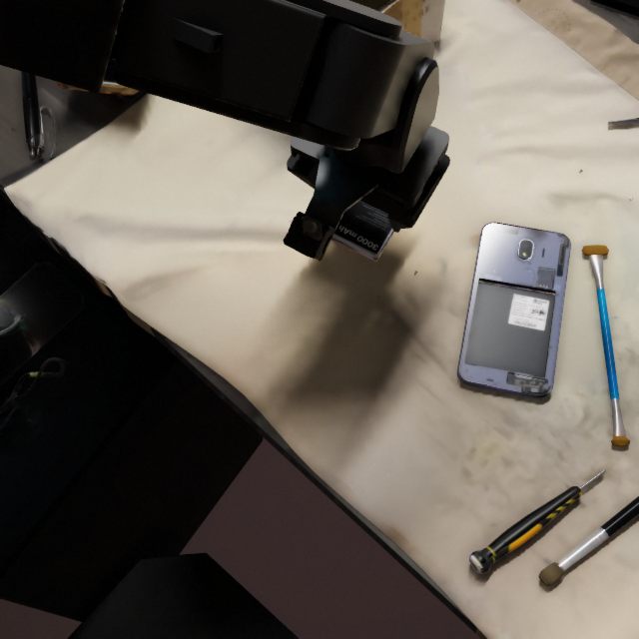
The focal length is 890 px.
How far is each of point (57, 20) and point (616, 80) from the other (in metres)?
0.58

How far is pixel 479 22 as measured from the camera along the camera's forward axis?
889 millimetres

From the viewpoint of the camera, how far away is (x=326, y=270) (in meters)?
0.79

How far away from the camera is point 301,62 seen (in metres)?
0.49

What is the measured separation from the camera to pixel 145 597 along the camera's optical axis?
1.16 m

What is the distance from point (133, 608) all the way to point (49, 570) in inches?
7.40

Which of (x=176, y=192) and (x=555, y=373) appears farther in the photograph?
(x=176, y=192)

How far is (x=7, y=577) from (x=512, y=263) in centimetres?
59.6

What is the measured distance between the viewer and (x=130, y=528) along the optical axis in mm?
1158

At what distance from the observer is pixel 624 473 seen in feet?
2.31

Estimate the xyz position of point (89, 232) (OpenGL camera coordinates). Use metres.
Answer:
(-0.210, 0.080, -0.815)

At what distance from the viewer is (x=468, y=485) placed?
70.7 cm

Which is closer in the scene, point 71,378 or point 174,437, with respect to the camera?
point 71,378

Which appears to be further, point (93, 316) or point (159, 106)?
point (93, 316)

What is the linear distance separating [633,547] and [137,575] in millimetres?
701

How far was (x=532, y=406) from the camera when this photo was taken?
730 mm

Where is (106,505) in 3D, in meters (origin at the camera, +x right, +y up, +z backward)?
(-0.249, -0.218, -1.044)

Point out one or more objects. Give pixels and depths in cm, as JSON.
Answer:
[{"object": "blue handled brush", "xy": [594, 252], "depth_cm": 77.3}, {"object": "black handled brush", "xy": [548, 574], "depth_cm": 66.8}, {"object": "yellow black screwdriver", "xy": [541, 516], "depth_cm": 68.0}]
